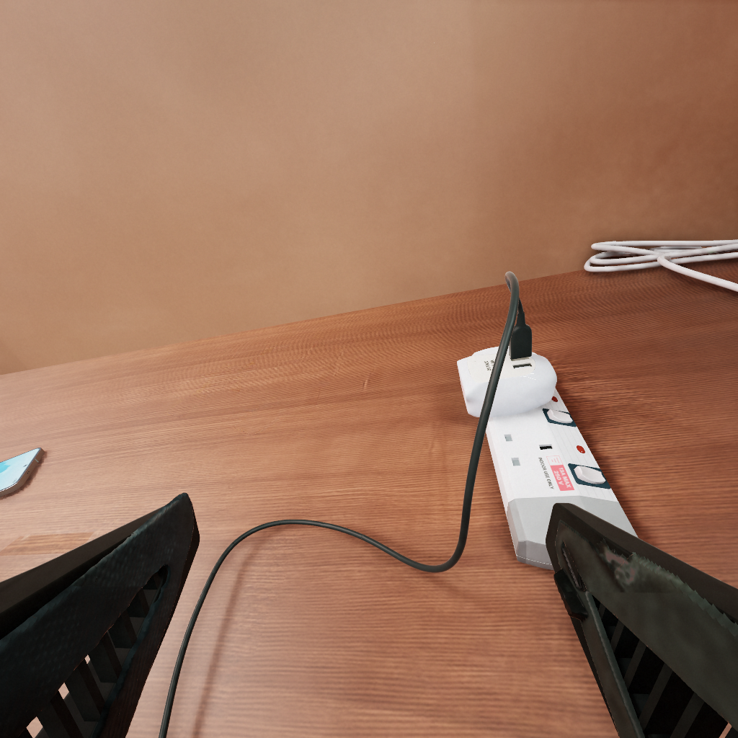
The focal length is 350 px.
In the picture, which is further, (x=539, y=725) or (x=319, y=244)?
(x=319, y=244)

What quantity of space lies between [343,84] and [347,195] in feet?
0.400

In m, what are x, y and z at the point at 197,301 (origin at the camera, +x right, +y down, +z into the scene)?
(-0.297, -0.116, 0.599)

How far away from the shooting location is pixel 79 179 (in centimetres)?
50.0

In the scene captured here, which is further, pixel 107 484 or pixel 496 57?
pixel 496 57

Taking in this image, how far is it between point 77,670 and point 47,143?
680mm

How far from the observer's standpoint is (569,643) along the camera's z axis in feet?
0.570

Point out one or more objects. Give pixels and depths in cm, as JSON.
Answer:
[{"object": "black charger cable", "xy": [505, 343], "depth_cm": 14.0}, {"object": "white power cord", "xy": [666, 249], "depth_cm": 49.4}, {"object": "phone", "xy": [19, 470], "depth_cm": 39.4}]

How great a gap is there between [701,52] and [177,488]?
2.372 ft

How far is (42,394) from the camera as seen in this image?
0.578 m

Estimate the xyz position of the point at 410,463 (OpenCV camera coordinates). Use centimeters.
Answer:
(3.5, 7.9, 28.9)

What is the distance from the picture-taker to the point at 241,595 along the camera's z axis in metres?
0.230

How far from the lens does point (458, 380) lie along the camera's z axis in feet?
1.195

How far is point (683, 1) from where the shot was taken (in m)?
0.365

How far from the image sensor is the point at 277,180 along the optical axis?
485 millimetres

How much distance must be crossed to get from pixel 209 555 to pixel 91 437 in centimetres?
29.2

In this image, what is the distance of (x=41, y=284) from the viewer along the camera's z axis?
59.9cm

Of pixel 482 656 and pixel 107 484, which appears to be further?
pixel 107 484
